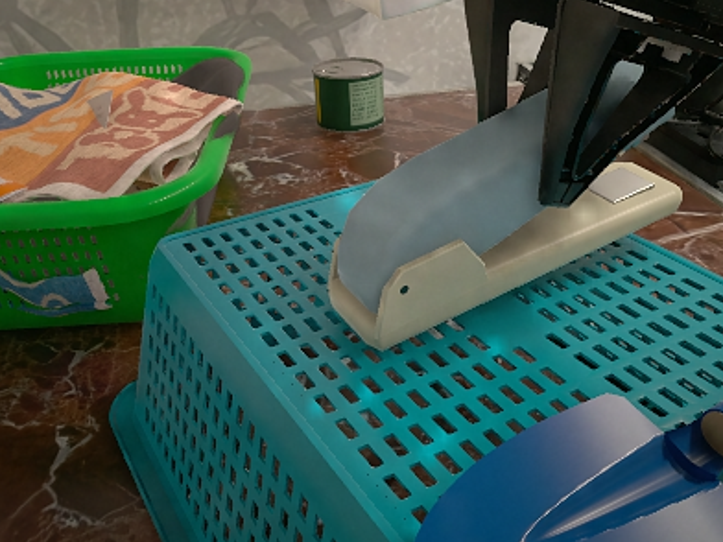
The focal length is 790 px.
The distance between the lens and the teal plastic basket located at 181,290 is 345 millimeters.
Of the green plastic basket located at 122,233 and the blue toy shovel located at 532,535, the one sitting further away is the green plastic basket.
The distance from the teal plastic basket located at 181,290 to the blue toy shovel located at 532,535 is 193 millimeters.
